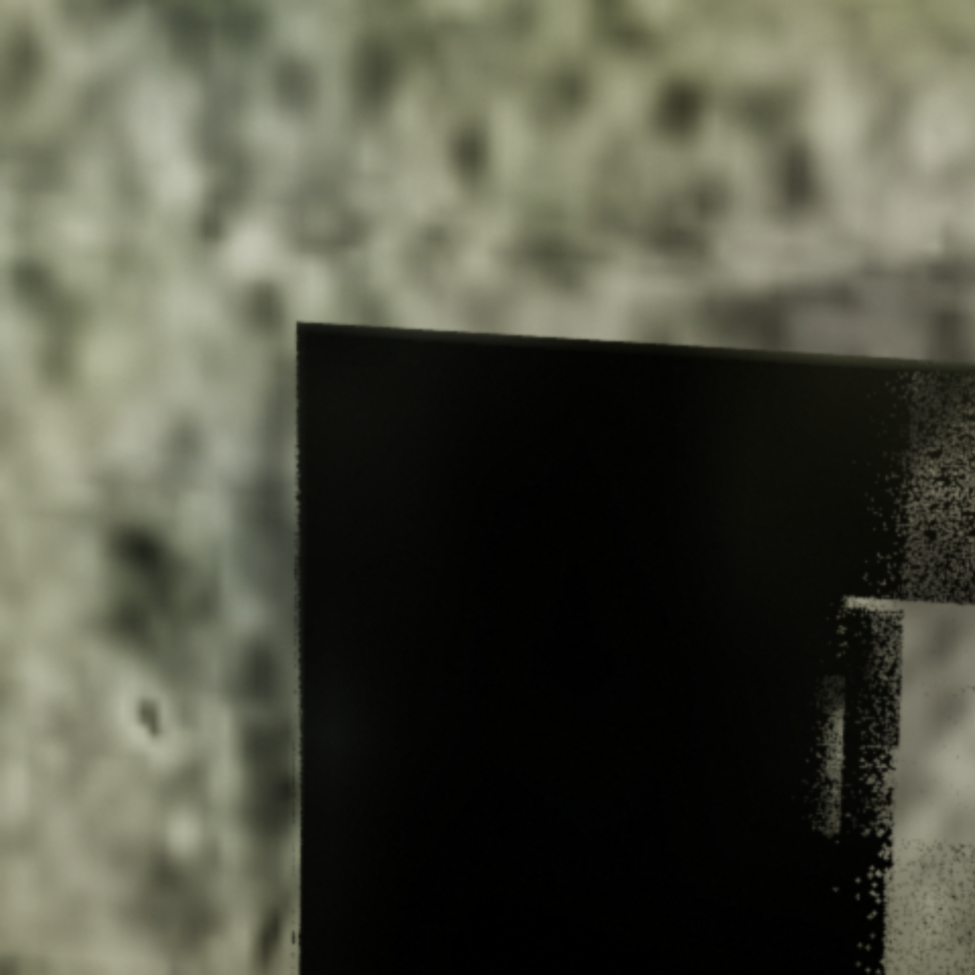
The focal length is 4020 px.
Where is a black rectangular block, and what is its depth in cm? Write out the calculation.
Position in the image: (466, 734)
Endpoints: (298, 647), (901, 657)
Apparent size = sqrt((901 - 298)**2 + (657 - 647)**2) = 603 px
True size ~ 5.7 cm
Depth = focal length * true size / apparent size = 4020 * 5.7 / 603 = 38.0 cm
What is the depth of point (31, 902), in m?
0.387
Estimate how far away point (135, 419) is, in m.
0.375
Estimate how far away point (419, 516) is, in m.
0.372
